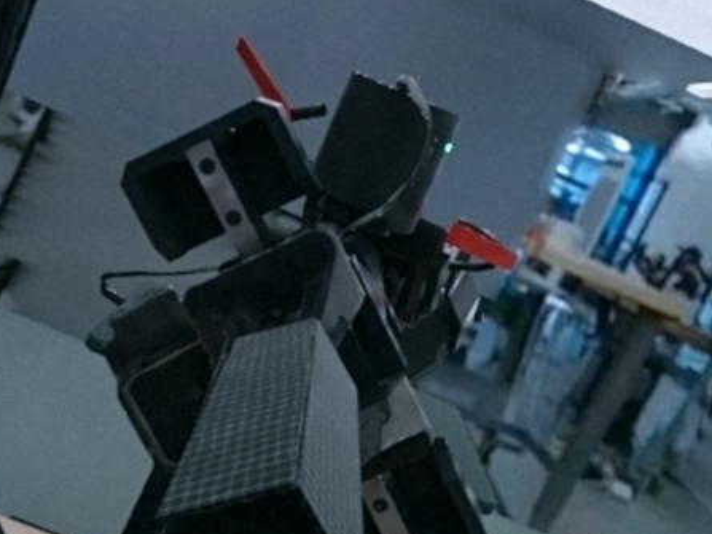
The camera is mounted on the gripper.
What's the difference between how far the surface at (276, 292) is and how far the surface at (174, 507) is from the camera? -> Roughly 14.3 cm.
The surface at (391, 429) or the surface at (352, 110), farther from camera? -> The surface at (352, 110).
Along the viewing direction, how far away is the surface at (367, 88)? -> Roughly 35.6 cm.
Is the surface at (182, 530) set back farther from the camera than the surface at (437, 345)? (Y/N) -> N.
